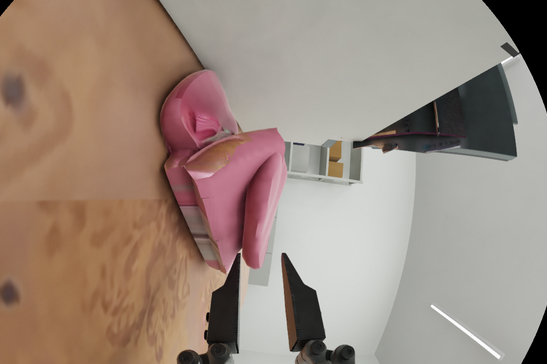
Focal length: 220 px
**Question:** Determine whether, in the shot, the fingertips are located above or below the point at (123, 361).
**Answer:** Above.

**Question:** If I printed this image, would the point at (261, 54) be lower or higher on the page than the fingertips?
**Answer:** Higher.

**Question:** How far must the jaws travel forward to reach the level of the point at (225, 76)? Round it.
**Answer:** Approximately 10 cm.

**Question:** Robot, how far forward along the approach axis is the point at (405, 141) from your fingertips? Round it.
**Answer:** Approximately 16 cm.

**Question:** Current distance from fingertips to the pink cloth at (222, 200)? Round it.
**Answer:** Approximately 4 cm.

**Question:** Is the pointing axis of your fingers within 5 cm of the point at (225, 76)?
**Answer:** No.

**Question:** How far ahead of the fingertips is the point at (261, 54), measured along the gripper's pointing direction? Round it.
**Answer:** Approximately 7 cm.

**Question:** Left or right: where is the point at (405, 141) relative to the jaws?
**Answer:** Right.

